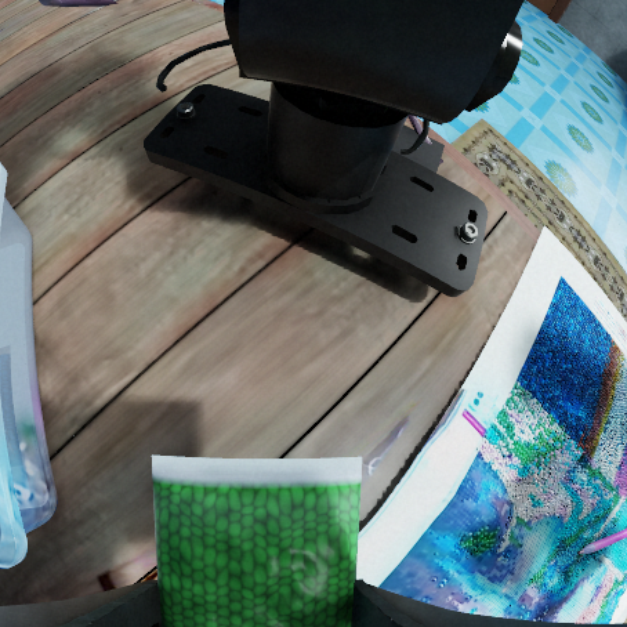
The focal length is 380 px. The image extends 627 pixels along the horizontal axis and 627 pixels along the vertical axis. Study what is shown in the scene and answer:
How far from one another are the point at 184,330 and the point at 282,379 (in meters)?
0.059

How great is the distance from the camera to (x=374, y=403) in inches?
7.74

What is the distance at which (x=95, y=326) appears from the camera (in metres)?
0.184

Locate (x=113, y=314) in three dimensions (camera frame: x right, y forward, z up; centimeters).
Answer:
(-11.1, 18.8, 0.1)

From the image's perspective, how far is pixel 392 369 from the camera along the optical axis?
20.5cm

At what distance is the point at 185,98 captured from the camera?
0.201 metres

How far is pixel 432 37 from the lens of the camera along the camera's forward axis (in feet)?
0.245

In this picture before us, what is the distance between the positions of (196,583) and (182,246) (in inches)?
7.32

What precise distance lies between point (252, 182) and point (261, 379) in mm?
102

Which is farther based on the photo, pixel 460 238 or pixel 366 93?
pixel 460 238

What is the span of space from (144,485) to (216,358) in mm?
77

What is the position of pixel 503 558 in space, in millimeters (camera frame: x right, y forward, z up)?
(120, 172, -142)

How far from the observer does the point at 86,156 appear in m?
0.221

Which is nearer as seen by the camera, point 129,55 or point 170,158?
point 170,158

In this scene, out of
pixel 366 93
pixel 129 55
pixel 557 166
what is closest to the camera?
pixel 366 93

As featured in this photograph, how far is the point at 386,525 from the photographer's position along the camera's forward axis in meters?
0.172

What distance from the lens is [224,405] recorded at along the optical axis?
0.183 meters

